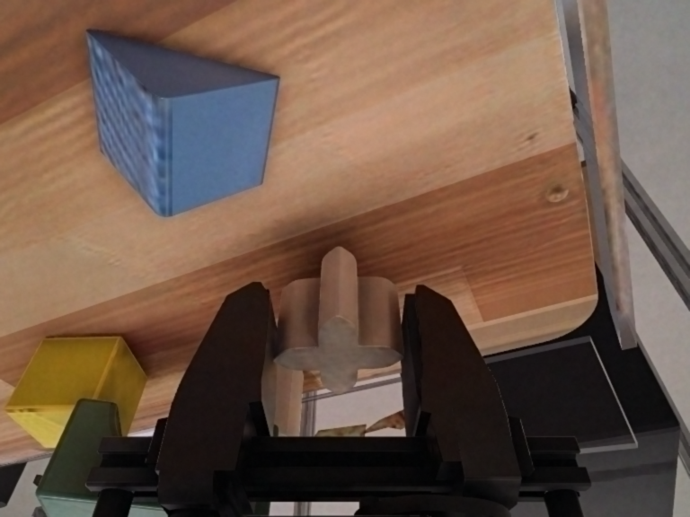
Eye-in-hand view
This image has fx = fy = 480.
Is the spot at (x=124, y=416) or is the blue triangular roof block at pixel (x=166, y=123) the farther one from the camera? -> The spot at (x=124, y=416) sits farther back.
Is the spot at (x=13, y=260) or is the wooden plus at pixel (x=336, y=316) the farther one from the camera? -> The spot at (x=13, y=260) sits farther back.
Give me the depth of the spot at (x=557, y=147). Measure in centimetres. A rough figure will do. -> Depth: 12 centimetres.
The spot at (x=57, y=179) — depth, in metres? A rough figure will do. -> The camera is 0.12 metres from the spot at (x=57, y=179).
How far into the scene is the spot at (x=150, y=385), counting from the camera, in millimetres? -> That's 196 millimetres.
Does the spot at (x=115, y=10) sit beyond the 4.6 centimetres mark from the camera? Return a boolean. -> True
